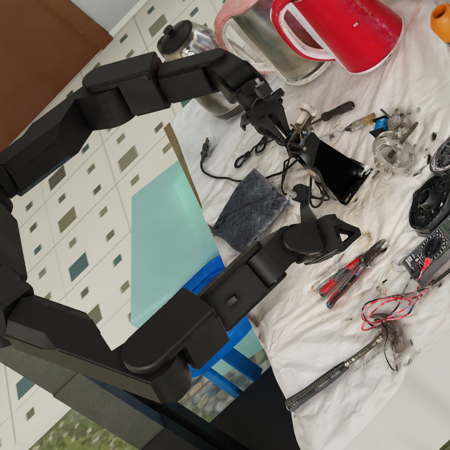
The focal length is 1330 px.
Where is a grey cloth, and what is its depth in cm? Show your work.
Position in the image: (258, 204)
Edges: (227, 242), (272, 185)
Size in pixels = sqrt((272 - 227)^2 + (242 - 185)^2) = 73 px
Actual size ≈ 15.8 cm
Depth = focal length * actual size / size in pixels = 1330 * 15.8 / 73 = 287.9 cm
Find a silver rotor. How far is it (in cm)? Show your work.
Position in the image: (386, 161)
Edges: (394, 130), (397, 172)
Size in pixels = sqrt((397 - 394)^2 + (172 - 130)^2) = 42 px
Actual size ≈ 8.7 cm
Depth = focal length * actual size / size in pixels = 1330 * 8.7 / 42 = 275.5 cm
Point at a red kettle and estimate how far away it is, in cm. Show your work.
Position in the image: (368, 37)
Edges: (281, 37), (402, 37)
Size in pixels = 402 - 281 = 121 px
Actual size ≈ 26.2 cm
Depth = focal length * actual size / size in pixels = 1330 * 26.2 / 121 = 288.0 cm
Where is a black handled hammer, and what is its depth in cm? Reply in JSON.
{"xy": [336, 371], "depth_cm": 240.5}
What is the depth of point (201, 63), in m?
2.728
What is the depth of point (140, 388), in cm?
219.7
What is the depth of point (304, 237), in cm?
232.2
